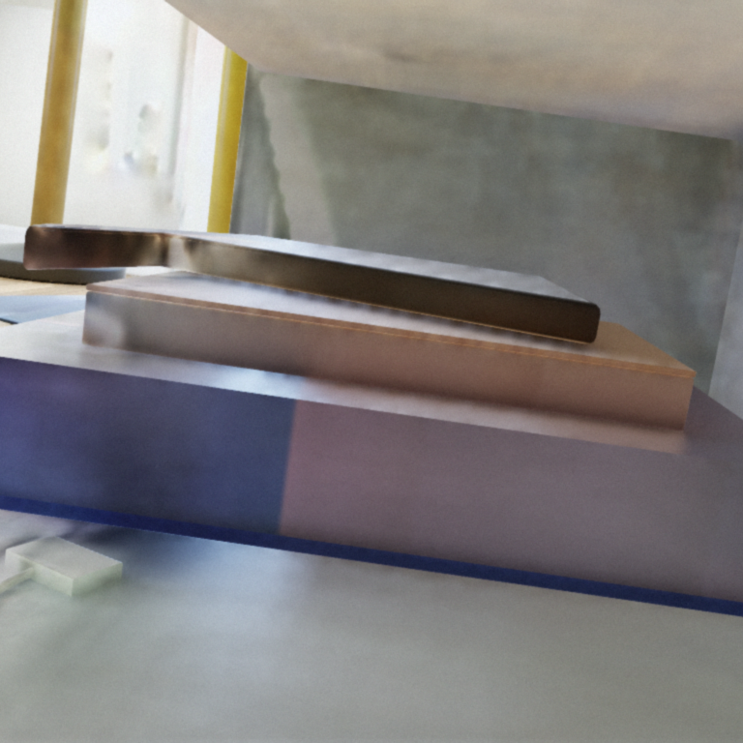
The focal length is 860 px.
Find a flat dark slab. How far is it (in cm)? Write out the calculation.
Pixel: (470, 284)
Edges: (25, 236), (600, 313)
Size in pixels = √((600 − 25)² + (313 − 236)²) = 580 px
Real size ≈ 18.6 cm
Depth = focal length × real size ÷ size in pixels = 860 × 18.6 ÷ 580 = 27.6 cm
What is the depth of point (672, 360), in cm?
29.4
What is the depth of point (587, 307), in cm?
28.4
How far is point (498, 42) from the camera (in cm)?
33.1
